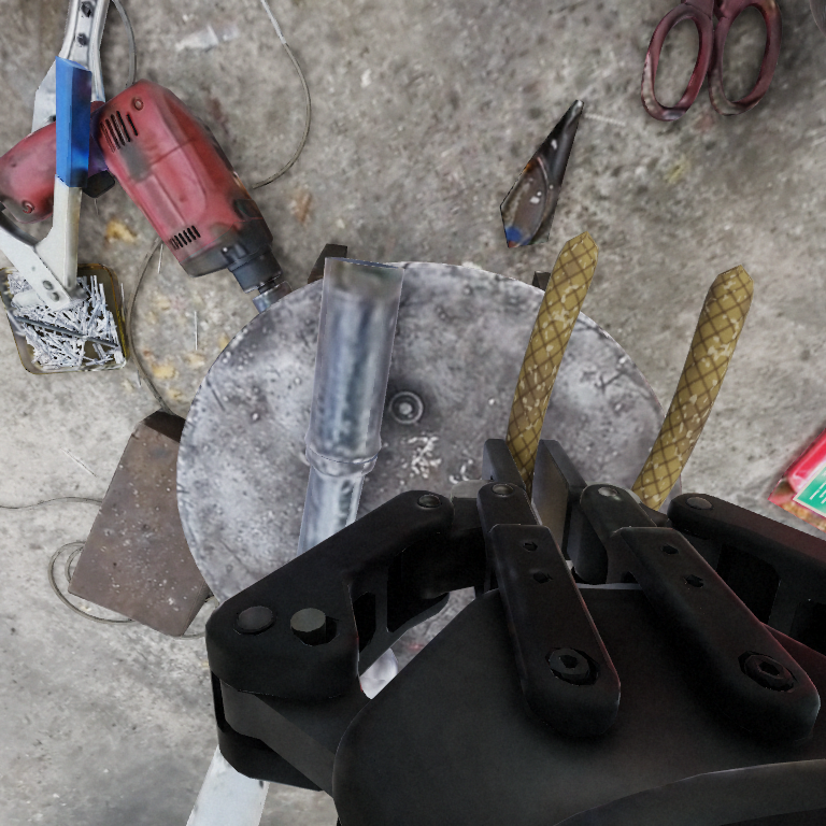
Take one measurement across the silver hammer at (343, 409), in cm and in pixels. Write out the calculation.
Real size ≈ 2.8 cm
Opposite edges: (310, 406), (382, 414)
Apparent size = √((382 − 310)² + (414 − 406)²) = 72 px
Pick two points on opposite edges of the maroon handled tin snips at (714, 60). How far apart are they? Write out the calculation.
Real size ≈ 9.5 cm
Opposite edges: (645, 60), (777, 60)
Apparent size = 777 − 645 = 132 px
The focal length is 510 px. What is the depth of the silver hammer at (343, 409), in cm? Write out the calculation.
Depth = focal length × real size / apparent size = 510 × 2.8 / 72 = 19.8 cm
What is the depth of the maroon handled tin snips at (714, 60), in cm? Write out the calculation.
Depth = focal length × real size / apparent size = 510 × 9.5 / 132 = 36.7 cm
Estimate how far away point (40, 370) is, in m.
0.514
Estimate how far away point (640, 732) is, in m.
0.063
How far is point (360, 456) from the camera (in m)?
0.201
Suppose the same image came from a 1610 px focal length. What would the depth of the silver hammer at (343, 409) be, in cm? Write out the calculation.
Depth = focal length × real size / apparent size = 1610 × 2.8 / 72 = 62.6 cm
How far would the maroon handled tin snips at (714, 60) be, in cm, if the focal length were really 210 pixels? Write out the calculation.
Depth = focal length × real size / apparent size = 210 × 9.5 / 132 = 15.1 cm
